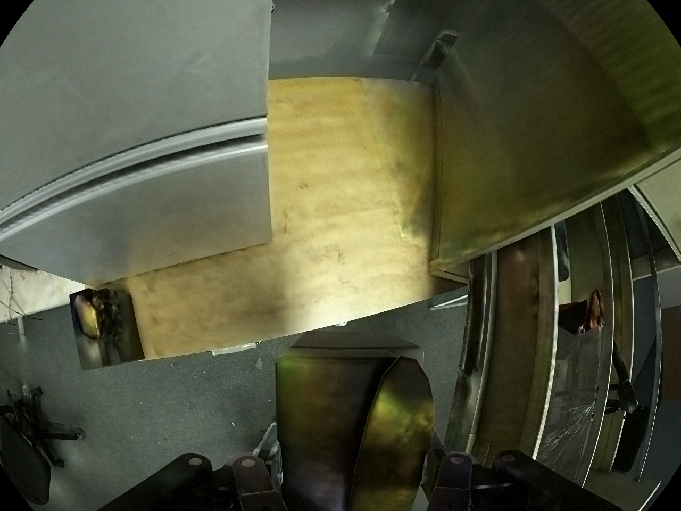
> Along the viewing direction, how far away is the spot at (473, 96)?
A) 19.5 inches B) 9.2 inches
A
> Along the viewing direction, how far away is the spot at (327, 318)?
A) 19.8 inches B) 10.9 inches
A
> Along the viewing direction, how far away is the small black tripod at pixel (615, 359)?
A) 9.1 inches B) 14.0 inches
A
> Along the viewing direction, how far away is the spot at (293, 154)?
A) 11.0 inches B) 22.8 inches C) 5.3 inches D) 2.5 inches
B
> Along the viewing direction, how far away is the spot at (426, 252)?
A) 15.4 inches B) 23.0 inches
B
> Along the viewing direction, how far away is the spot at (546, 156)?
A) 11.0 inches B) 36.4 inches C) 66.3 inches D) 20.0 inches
A
